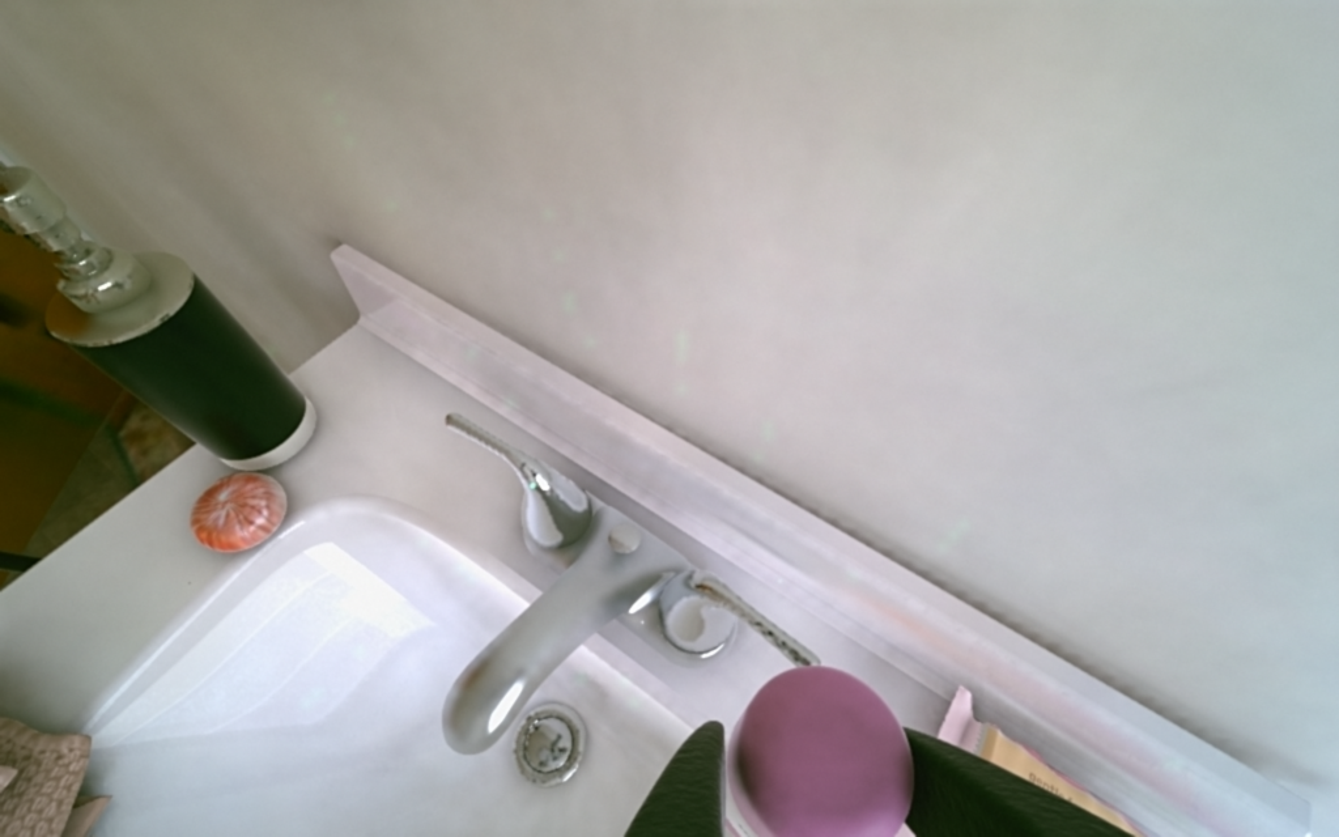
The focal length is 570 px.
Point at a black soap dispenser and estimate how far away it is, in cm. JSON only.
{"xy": [209, 362], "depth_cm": 31.5}
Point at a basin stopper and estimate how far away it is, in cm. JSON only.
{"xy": [547, 752], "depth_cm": 40.9}
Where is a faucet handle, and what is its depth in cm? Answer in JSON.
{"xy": [696, 623], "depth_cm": 28.5}
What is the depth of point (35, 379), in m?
1.290
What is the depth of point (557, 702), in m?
0.433
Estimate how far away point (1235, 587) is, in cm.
19.0
